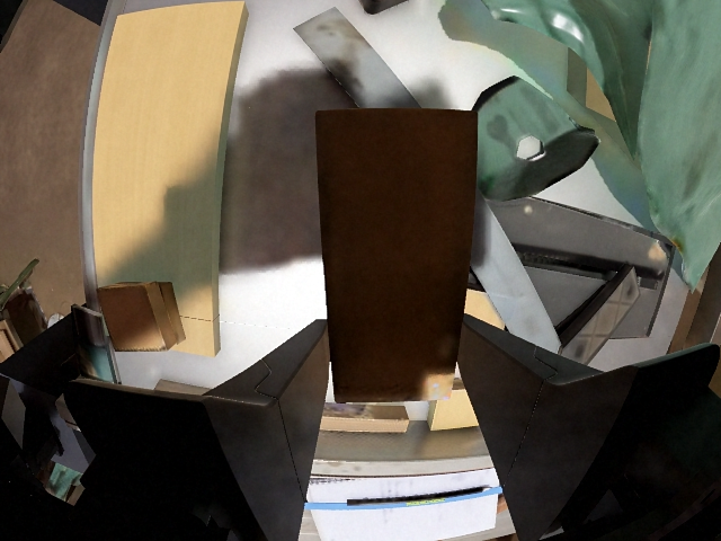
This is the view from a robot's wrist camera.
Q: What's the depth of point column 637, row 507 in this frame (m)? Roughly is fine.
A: 0.03m from the camera.
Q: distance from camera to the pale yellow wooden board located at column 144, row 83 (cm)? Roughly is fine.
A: About 16cm.
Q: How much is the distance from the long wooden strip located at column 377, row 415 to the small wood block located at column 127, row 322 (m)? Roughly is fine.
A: Somewhere around 0.20m.
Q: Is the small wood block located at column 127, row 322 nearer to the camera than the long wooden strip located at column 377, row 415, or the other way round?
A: The small wood block is the nearer one.
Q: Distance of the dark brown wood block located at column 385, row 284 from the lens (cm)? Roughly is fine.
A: 9cm or so.
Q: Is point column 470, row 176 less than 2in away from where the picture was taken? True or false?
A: false
